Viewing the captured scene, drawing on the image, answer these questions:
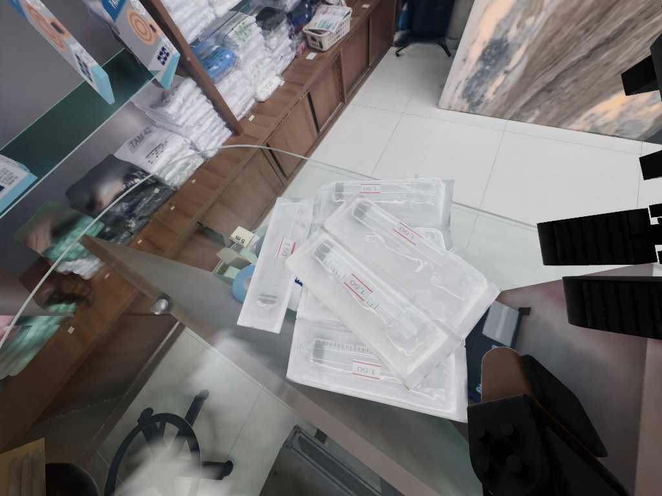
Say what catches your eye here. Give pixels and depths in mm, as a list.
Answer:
- white syringe pack (265, 284): 178 mm

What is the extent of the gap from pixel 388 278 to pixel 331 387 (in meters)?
0.104

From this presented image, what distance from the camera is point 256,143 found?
100.7 centimetres

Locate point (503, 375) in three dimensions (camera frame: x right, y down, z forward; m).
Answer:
(0.068, 0.050, 0.076)

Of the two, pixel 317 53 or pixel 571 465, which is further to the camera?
pixel 317 53

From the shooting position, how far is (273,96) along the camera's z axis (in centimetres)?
111.3

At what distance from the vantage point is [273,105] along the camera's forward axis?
1086 millimetres

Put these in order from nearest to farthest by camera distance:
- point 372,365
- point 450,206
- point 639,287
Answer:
point 639,287
point 372,365
point 450,206

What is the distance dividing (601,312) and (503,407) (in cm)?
7.2

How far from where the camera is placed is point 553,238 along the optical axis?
98 millimetres

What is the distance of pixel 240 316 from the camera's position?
19.7 cm

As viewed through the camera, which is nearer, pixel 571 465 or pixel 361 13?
pixel 571 465

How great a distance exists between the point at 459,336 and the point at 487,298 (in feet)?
0.119

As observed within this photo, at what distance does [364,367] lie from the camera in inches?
5.65

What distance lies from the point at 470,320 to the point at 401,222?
0.089 m

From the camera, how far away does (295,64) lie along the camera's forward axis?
118.7 cm

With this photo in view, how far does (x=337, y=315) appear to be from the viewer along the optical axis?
0.519ft

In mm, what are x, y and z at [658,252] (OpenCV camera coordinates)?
(136, 2, 80)
